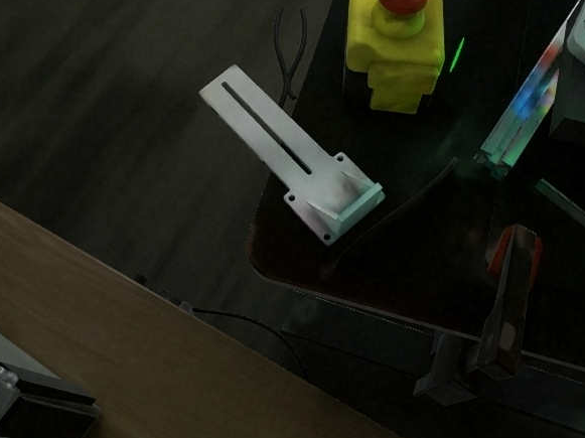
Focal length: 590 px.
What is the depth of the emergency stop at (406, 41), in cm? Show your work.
Actual size ~ 7.0 cm
Edges: (345, 37), (443, 44)
Apparent size = sqrt((443 - 345)**2 + (44 - 37)**2) = 98 px
Depth = focal length * actual size / apparent size = 590 * 7.0 / 98 = 42.1 cm
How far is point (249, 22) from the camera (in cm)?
154.0
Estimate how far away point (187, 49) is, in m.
1.509
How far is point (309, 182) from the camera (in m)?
0.448
